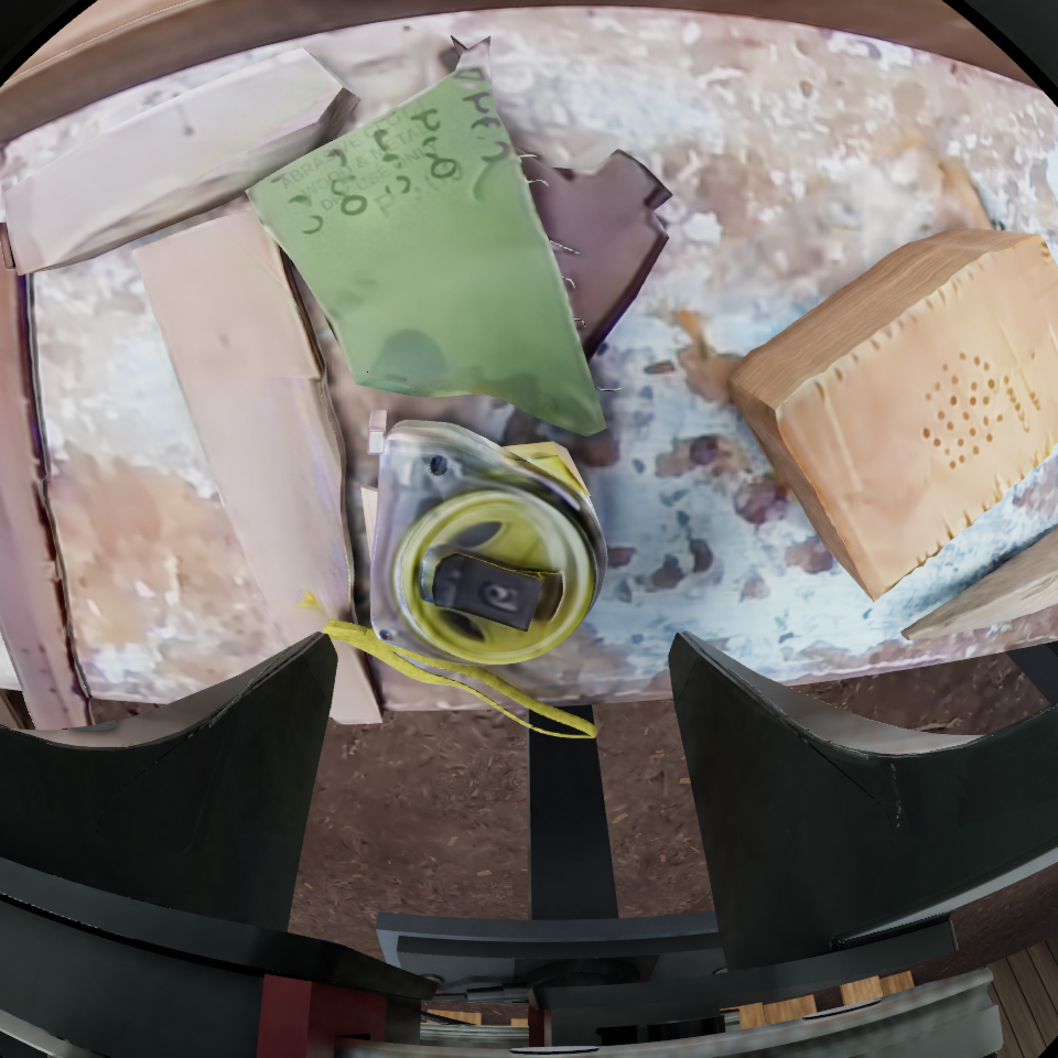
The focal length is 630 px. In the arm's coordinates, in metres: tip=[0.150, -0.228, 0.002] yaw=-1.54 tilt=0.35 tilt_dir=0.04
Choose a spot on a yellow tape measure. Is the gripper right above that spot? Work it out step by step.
Yellow tape measure: at (459, 594)
Spot straight below the gripper: (501, 574)
Gap right in the image ~ -0.012 m
Gap up in the image ~ -0.006 m
Image right, in the arm's axes = (cos(yaw), sin(yaw)) = (cos(-1.54), sin(-1.54)) = (0.031, -1.000)
Image up, in the arm's axes = (-sin(yaw), cos(yaw)) = (1.000, 0.031)
Move = gap right * image right + gap up * image up = -0.012 * (0.031, -1.000) + (-0.006) * (1.000, 0.031) = (-0.006, 0.012) m
Goal = tip + move = (0.150, -0.228) + (-0.006, 0.012) = (0.144, -0.216) m
Length of the move = sqrt((-0.006)**2 + 0.012**2) = 0.013 m
Lined up (within 0.02 m)? 0.013 < 0.02, so yes
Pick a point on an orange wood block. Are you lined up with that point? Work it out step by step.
Orange wood block: at (971, 387)
Spot straight below the gripper: (501, 574)
Gap right in the image ~ 0.125 m
Gap up in the image ~ 0.059 m
Image right, in the arm's axes = (cos(yaw), sin(yaw)) = (cos(-1.54), sin(-1.54)) = (0.031, -1.000)
Image up, in the arm's axes = (-sin(yaw), cos(yaw)) = (1.000, 0.031)
Move = gap right * image right + gap up * image up = 0.125 * (0.031, -1.000) + 0.059 * (1.000, 0.031) = (0.063, -0.123) m
Goal = tip + move = (0.150, -0.228) + (0.063, -0.123) = (0.213, -0.351) m
Length of the move = sqrt(0.063**2 + (-0.123)**2) = 0.138 m
Lined up (within 0.02 m)? 0.138 >= 0.02, so no
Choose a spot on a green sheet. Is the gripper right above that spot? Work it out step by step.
Green sheet: at (467, 257)
Spot straight below the gripper: (501, 574)
Gap right in the image ~ -0.010 m
Gap up in the image ~ 0.080 m
Image right, in the arm's axes = (cos(yaw), sin(yaw)) = (cos(-1.54), sin(-1.54)) = (0.031, -1.000)
Image up, in the arm's axes = (-sin(yaw), cos(yaw)) = (1.000, 0.031)
Move = gap right * image right + gap up * image up = -0.010 * (0.031, -1.000) + 0.080 * (1.000, 0.031) = (0.080, 0.012) m
Goal = tip + move = (0.150, -0.228) + (0.080, 0.012) = (0.230, -0.216) m
Length of the move = sqrt(0.080**2 + 0.012**2) = 0.081 m
Lined up (within 0.02 m)? 0.081 >= 0.02, so no
